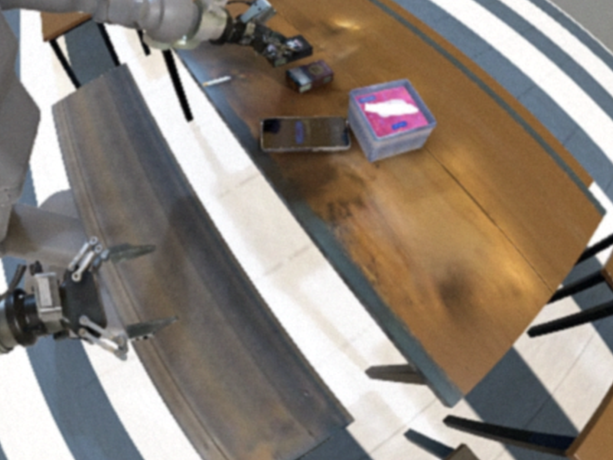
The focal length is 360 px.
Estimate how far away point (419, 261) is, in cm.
60.0
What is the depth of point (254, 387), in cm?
74.9
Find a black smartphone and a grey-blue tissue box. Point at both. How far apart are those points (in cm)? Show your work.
Black smartphone: pixel (318, 136), depth ≈ 70.1 cm
Grey-blue tissue box: pixel (410, 140), depth ≈ 66.8 cm
Difference across the image ≈ 17.8 cm
Depth difference = 70.1 - 66.8 = 3.3 cm
Straight-line distance = √(difference across the image² + depth difference²) = √(17.8² + 3.3²) = 18.1 cm
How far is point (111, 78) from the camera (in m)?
1.197
